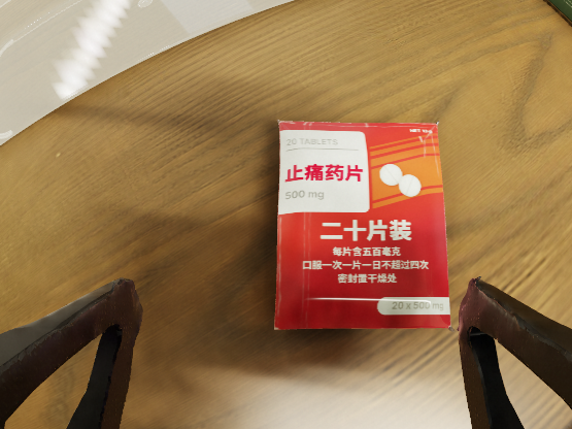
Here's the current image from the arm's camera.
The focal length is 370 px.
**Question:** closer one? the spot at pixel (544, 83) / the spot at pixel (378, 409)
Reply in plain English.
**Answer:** Of the two, the spot at pixel (544, 83) and the spot at pixel (378, 409), the one nearest the camera is the spot at pixel (378, 409).

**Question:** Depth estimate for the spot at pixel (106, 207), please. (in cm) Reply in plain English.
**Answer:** The spot at pixel (106, 207) sits 18.0 cm from the camera.

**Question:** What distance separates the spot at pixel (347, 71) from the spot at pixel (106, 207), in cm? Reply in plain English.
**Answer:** Measured in 3D, the distance from the spot at pixel (347, 71) to the spot at pixel (106, 207) is 15.1 cm.

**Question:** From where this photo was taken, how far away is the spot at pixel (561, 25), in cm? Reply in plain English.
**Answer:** The camera sees the spot at pixel (561, 25) at a depth of 19.7 cm.

